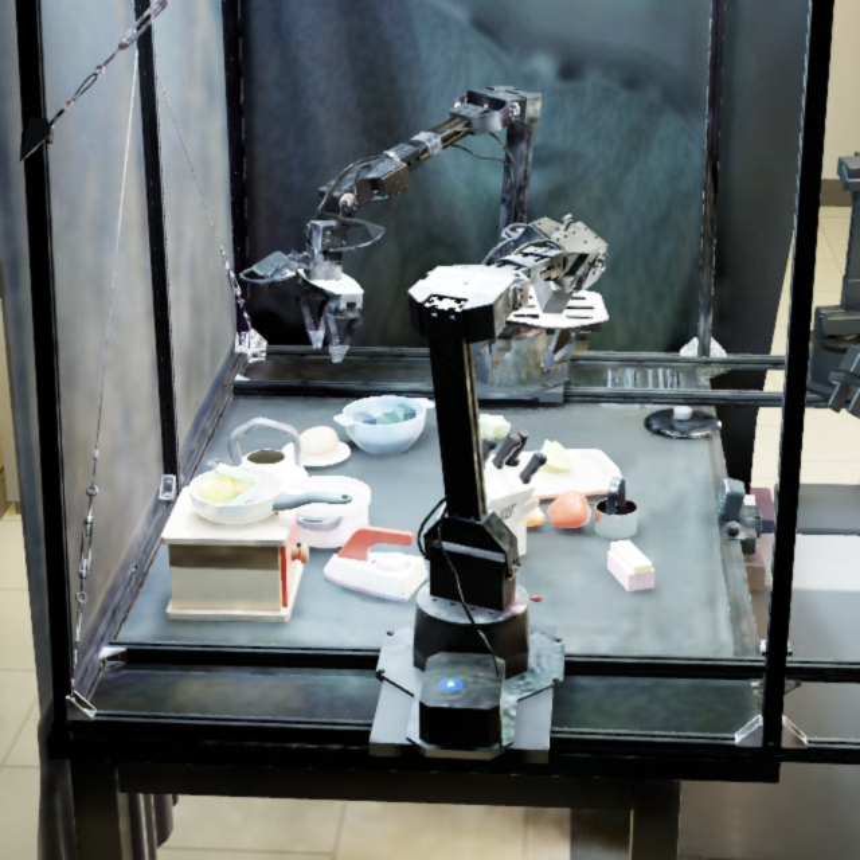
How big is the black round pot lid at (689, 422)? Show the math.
Actual size ≈ 11.2 cm
Edges: (643, 422), (719, 422)
Apparent size = 719 − 643 = 76 px
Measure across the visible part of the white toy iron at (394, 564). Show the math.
Actual size ≈ 11.1 cm
Edges: (340, 551), (427, 572)
Apparent size = √((427 − 340)² + (572 − 551)²) = 89 px
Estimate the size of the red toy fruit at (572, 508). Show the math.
Actual size ≈ 5.5 cm
Edges: (555, 526), (584, 497)
Apparent size = √((584 − 555)² + (526 − 497)²) = 41 px
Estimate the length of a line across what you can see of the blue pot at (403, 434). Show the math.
Actual size ≈ 12.2 cm
Edges: (341, 425), (424, 425)
Apparent size = 424 − 341 = 83 px
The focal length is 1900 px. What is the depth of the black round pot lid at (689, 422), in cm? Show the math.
Distance from the camera = focal length × actual size / apparent size = 1900 × 11.2 / 76 = 280.0 cm
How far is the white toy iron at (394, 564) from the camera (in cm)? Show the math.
Distance from the camera = focal length × actual size / apparent size = 1900 × 11.1 / 89 = 237.0 cm
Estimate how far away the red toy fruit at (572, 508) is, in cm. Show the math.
Distance from the camera = focal length × actual size / apparent size = 1900 × 5.5 / 41 = 254.9 cm
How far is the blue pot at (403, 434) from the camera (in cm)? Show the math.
Distance from the camera = focal length × actual size / apparent size = 1900 × 12.2 / 83 = 279.3 cm
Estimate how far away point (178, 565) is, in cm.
224.3
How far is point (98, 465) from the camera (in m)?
2.216
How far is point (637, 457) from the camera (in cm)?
272.5
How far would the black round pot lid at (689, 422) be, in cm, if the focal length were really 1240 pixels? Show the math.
Distance from the camera = focal length × actual size / apparent size = 1240 × 11.2 / 76 = 182.7 cm
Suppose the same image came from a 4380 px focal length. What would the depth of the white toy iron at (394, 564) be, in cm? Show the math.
Distance from the camera = focal length × actual size / apparent size = 4380 × 11.1 / 89 = 546.3 cm
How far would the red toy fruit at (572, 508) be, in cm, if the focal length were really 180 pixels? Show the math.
Distance from the camera = focal length × actual size / apparent size = 180 × 5.5 / 41 = 24.1 cm
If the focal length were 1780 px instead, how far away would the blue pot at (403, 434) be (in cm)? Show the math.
Distance from the camera = focal length × actual size / apparent size = 1780 × 12.2 / 83 = 261.6 cm
